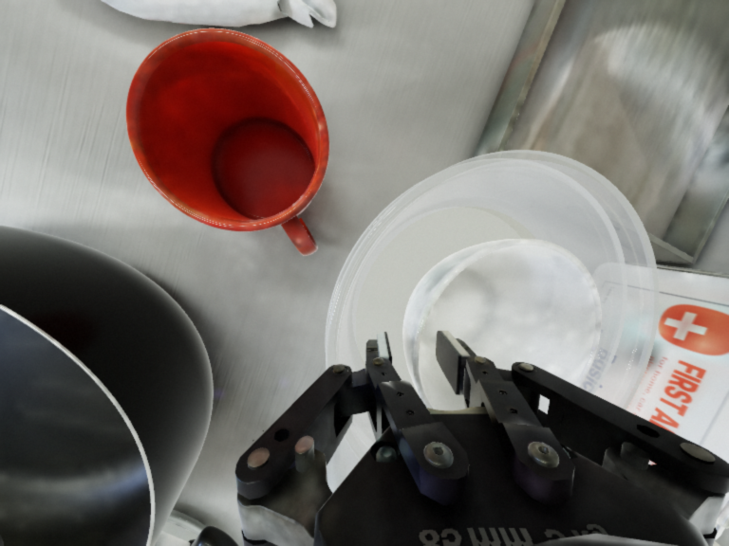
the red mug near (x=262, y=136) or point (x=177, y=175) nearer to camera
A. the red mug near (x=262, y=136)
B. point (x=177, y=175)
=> B
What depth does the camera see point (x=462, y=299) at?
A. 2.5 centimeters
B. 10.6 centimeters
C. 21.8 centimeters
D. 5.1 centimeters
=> C
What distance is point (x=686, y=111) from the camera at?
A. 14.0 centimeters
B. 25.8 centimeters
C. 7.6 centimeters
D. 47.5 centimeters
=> B
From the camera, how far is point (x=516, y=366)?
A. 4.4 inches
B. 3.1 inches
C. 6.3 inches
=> A
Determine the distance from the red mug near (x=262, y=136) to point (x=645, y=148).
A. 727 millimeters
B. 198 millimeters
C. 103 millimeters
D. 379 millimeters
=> D
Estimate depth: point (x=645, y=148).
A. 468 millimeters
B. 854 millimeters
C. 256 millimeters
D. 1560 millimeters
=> C
